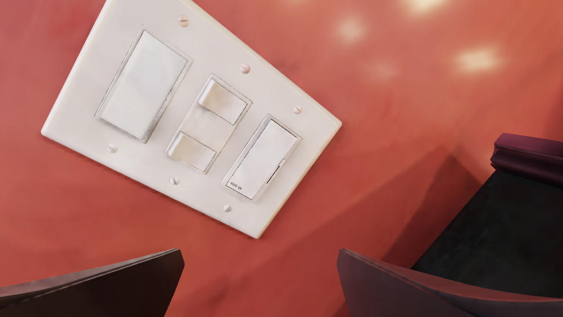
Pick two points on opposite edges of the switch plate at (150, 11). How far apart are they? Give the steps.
Real size ≈ 12.1 cm
Opposite edges: (159, 191), (237, 36)
Size in pixels = √((237 - 159)² + (191 - 36)²) = 174 px
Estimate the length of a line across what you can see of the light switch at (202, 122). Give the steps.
Real size ≈ 3.3 cm
Opposite edges: (187, 113), (229, 138)
Size in pixels = √((229 - 187)² + (138 - 113)²) = 49 px
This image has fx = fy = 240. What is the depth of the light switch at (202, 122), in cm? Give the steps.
Depth = focal length · real size / size in pixels = 240 · 3.3 / 49 = 16.2 cm
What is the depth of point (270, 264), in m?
0.232
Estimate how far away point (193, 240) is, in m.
0.208
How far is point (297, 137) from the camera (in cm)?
18.7
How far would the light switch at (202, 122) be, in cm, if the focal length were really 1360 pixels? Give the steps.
Depth = focal length · real size / size in pixels = 1360 · 3.3 / 49 = 91.6 cm
